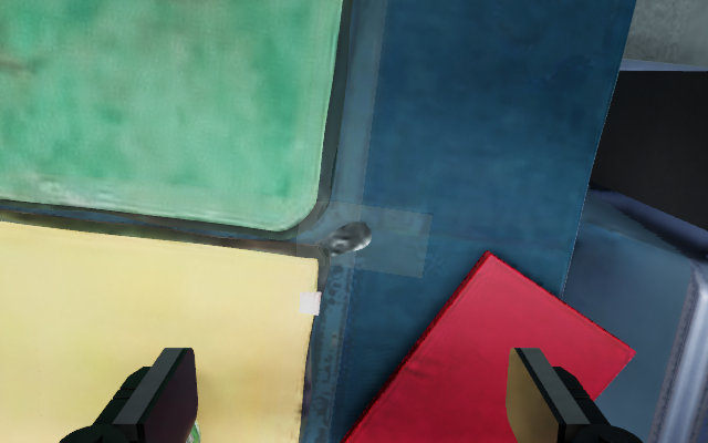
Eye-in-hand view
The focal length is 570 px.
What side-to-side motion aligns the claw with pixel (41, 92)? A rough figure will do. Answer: To be in line with pixel (41, 92), the fingertips should slide 9in left.
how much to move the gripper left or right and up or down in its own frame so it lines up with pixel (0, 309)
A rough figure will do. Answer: To center pixel (0, 309) on the tool axis, the gripper moves 11in left and 4in down.
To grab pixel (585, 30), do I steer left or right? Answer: Measured against the claw, pixel (585, 30) lies right.
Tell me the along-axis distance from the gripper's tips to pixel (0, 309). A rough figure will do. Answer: The along-axis distance from the fingertips to pixel (0, 309) works out to 11in.
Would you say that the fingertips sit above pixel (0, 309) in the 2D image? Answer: No.
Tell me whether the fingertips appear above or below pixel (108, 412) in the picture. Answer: The fingertips appear above pixel (108, 412) in the picture.
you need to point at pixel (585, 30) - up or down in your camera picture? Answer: In the wrist camera frame, the gripper points at pixel (585, 30) by going up.
